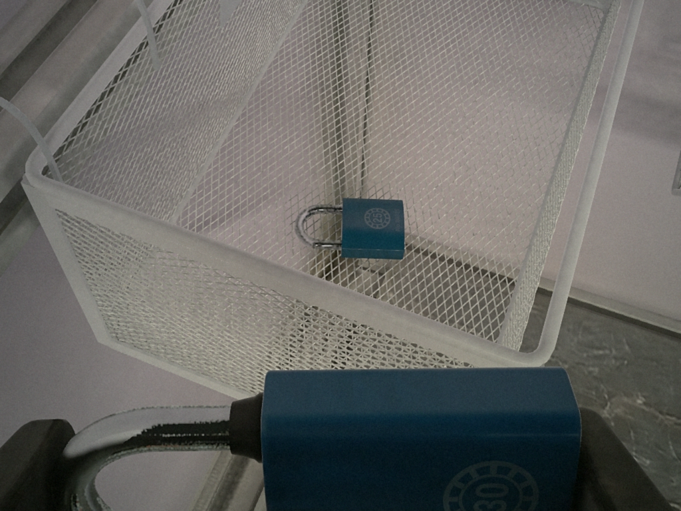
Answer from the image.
Operator: How far laterally do the gripper fingers have to travel to be aligned with the white mesh basket at (99, 210), in meters? Tell me briefly.
Robot: 0.056m to the left, more or less.
Operator: Give me the range from the camera to the white mesh basket at (99, 210). Report lengths in meters. Tell me briefly.
Robot: Roughly 0.190m from the viewpoint.
Operator: Project the fingertip-to-small blue padlock at (360, 237) vector onto the approach axis: how long is it, in meters? Tell me briefly.
Robot: That'd be 0.170m.
